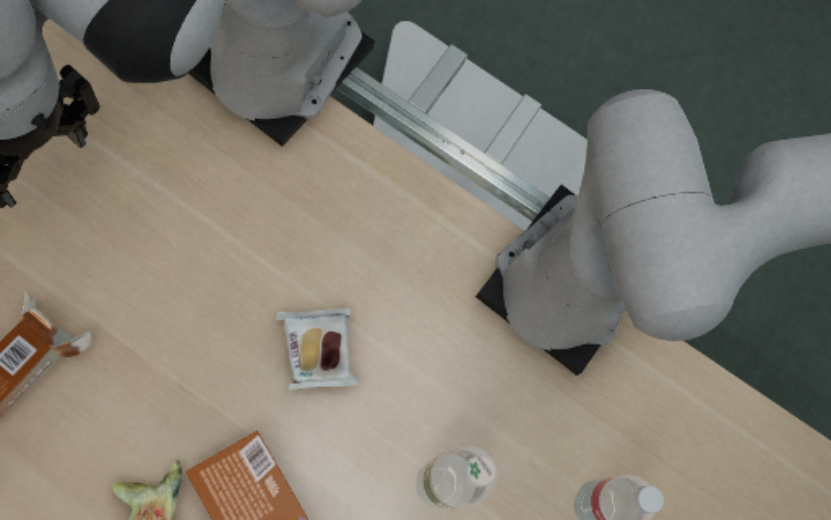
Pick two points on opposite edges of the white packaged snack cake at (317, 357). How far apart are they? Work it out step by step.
Physical size ≈ 9.4 cm
Endpoints: (312, 312), (321, 386)
Size in the image = sqrt((321 - 312)^2 + (386 - 312)^2) = 75 px
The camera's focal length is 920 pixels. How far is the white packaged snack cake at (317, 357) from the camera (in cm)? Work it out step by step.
Depth = focal length * physical size / size in the image = 920 * 9.4 / 75 = 115.3 cm
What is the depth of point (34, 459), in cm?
107.8
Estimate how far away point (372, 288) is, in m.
1.21
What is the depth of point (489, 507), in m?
1.15
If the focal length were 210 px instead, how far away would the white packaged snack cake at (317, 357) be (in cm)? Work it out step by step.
Depth = focal length * physical size / size in the image = 210 * 9.4 / 75 = 26.3 cm
